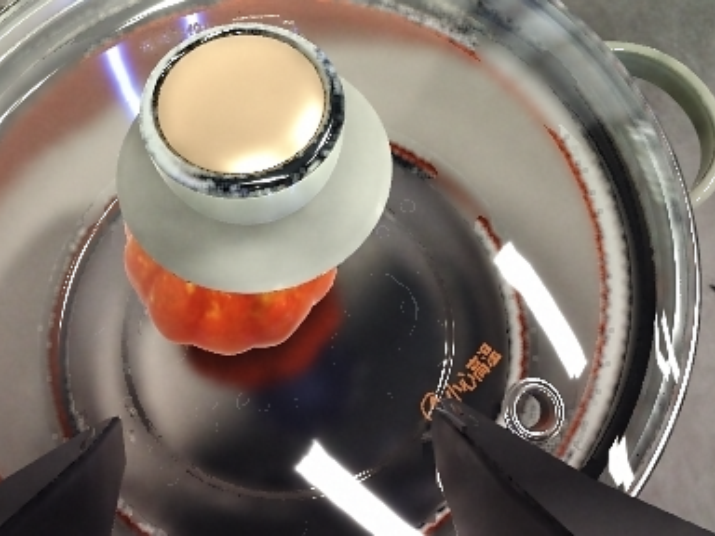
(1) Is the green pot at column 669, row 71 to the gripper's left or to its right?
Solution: right
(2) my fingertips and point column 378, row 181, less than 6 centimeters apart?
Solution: no
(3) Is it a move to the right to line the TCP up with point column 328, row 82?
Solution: yes
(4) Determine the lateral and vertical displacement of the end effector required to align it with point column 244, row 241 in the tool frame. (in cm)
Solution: left: 0.9, then up: 2.3
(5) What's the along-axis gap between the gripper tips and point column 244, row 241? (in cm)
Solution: 5.0
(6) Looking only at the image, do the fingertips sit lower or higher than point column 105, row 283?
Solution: lower
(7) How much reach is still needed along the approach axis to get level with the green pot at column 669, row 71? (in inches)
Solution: 5.2
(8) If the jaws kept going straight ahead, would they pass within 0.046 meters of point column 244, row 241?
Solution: yes
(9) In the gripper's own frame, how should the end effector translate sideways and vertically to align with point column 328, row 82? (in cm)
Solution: right: 1.0, then up: 6.0
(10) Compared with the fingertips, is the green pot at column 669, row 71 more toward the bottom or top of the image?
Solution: top
